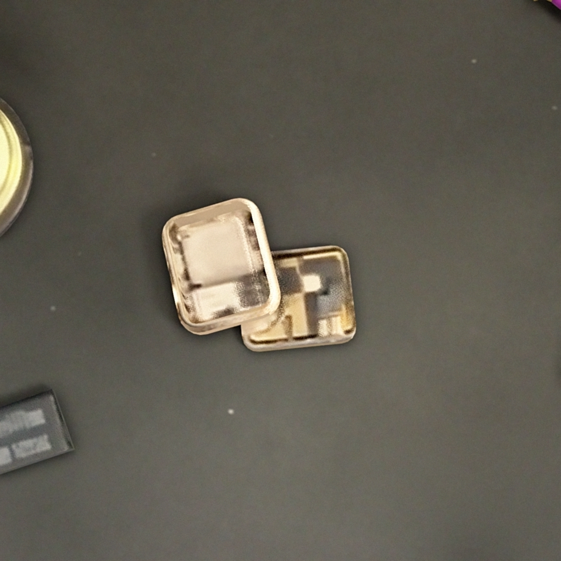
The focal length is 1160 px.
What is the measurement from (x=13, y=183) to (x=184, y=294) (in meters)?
0.068

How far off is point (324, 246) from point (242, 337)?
0.040m

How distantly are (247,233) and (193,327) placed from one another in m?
0.036

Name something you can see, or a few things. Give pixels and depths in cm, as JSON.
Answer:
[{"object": "dark grey battery", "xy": [34, 435], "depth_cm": 36.1}, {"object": "beige smartwatch case", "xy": [226, 249], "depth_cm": 37.5}]

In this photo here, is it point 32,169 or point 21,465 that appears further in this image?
point 32,169

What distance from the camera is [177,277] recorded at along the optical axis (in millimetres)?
372

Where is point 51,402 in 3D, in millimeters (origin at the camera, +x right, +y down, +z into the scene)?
(-72, 38, 364)

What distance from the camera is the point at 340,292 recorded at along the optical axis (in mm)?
374

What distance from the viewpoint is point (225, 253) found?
0.375 m

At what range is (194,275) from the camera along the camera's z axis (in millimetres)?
375

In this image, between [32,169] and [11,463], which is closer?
[11,463]

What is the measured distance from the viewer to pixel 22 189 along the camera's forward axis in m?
0.385

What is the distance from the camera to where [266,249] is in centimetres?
36.7

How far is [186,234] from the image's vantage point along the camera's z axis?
37.9cm

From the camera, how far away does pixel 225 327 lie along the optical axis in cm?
36.6

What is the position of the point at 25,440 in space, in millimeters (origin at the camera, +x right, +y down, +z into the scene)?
(-79, 50, 361)
